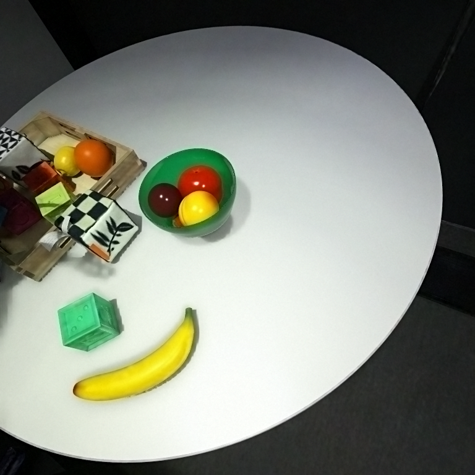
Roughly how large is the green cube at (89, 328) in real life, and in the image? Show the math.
Physical size ≈ 7.4 cm
Edges: (75, 301), (98, 345)
Apparent size = √((98 − 75)² + (345 − 301)²) = 50 px
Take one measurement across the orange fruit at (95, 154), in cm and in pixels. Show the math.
Physical size ≈ 6.8 cm
Edges: (80, 170), (105, 144)
Apparent size = √((105 − 80)² + (170 − 144)²) = 36 px
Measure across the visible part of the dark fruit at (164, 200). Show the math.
Physical size ≈ 5.3 cm
Edges: (159, 216), (170, 183)
Apparent size = √((170 − 159)² + (216 − 183)²) = 35 px
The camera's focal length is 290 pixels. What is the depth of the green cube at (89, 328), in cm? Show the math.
Depth = focal length × physical size / apparent size = 290 × 7.4 / 50 = 42.9 cm
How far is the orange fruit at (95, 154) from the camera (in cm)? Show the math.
Depth = focal length × physical size / apparent size = 290 × 6.8 / 36 = 54.8 cm
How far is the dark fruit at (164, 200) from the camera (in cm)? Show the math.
Depth = focal length × physical size / apparent size = 290 × 5.3 / 35 = 43.9 cm
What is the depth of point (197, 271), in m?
0.46
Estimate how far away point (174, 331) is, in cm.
42.2
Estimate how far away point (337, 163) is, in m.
0.52
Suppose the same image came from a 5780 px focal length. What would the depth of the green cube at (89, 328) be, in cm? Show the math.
Depth = focal length × physical size / apparent size = 5780 × 7.4 / 50 = 855.4 cm
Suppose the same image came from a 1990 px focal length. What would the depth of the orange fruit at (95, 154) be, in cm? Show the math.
Depth = focal length × physical size / apparent size = 1990 × 6.8 / 36 = 375.9 cm
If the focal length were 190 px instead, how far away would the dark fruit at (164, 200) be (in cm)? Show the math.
Depth = focal length × physical size / apparent size = 190 × 5.3 / 35 = 28.8 cm
